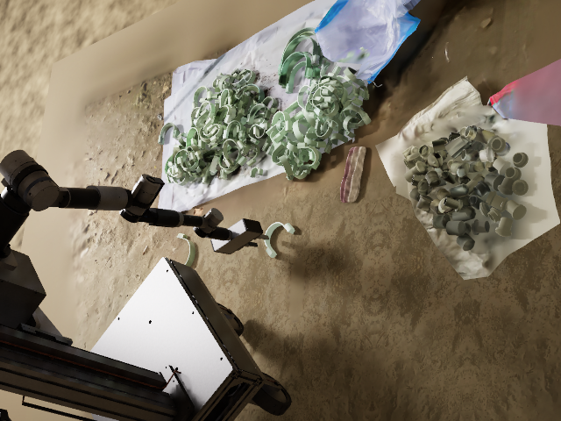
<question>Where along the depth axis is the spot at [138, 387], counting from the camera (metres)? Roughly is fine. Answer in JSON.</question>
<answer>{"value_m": 3.0}</answer>
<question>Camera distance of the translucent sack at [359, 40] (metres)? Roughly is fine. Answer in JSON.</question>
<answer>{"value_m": 3.6}</answer>
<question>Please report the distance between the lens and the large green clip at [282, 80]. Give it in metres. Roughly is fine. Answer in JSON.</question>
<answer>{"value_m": 3.8}</answer>
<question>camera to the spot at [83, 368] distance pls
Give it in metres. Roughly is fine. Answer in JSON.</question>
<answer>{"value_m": 2.9}</answer>
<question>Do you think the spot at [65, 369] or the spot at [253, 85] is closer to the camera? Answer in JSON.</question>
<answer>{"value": "spot at [65, 369]"}</answer>
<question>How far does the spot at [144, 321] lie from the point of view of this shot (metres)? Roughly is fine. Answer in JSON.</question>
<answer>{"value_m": 3.3}</answer>
